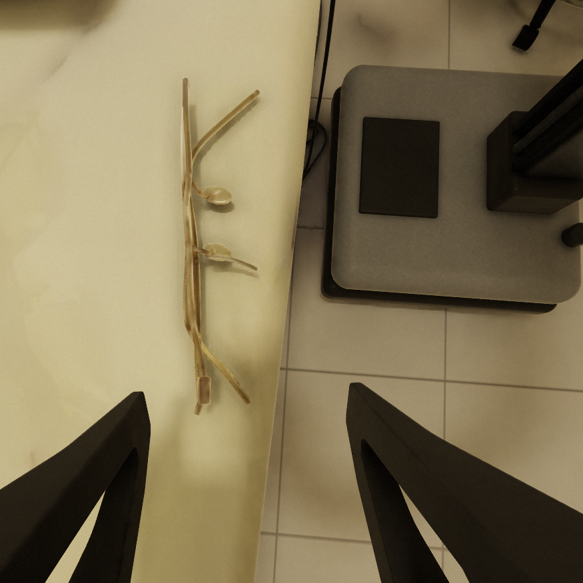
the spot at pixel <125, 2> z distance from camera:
0.195 metres.
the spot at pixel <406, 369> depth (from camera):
1.005 metres.
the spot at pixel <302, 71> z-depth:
0.199 metres.
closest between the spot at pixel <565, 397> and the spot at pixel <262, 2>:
The spot at pixel <262, 2>.
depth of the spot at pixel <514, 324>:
1.052 metres.
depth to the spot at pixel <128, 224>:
0.174 metres.
